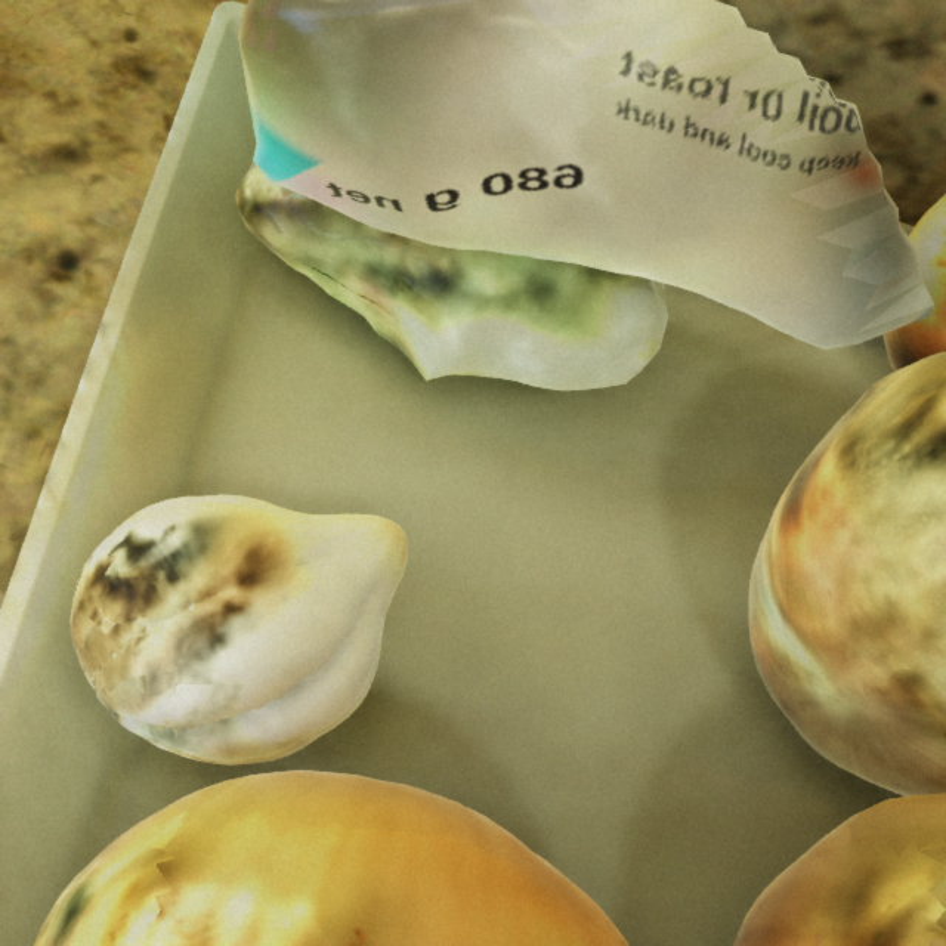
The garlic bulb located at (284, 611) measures 5 centimeters across.
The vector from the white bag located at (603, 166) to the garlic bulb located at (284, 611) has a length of 10 centimeters.
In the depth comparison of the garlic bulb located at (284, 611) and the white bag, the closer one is the garlic bulb.
